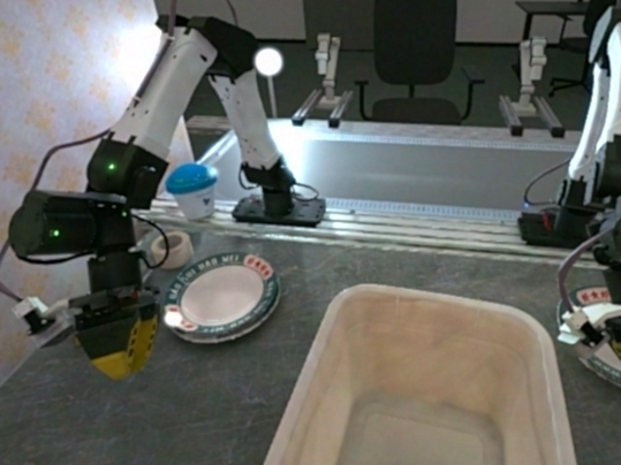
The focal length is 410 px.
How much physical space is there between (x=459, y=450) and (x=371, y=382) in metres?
0.13

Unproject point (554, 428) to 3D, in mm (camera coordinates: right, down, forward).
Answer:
(205, 158, 333)

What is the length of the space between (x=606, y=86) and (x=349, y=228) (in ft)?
1.75

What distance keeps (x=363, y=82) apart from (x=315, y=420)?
1.82 meters

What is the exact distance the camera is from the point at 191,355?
2.195 feet

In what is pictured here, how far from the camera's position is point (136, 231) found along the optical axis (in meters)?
1.00

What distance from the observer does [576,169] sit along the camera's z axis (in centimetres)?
64.3

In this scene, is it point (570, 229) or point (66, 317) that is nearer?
point (66, 317)

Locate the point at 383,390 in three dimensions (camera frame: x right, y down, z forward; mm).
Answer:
(105, 201, 559)

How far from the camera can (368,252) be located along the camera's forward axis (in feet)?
2.63

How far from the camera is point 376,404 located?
56.1 centimetres

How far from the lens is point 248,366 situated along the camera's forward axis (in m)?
0.64

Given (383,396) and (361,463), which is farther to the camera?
(383,396)

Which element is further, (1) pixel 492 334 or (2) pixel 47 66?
(2) pixel 47 66

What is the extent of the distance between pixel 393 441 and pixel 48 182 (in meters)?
0.69

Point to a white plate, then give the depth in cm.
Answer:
(210, 294), 73.9 cm

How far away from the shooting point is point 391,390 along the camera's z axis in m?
0.55

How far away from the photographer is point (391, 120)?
2.05 meters
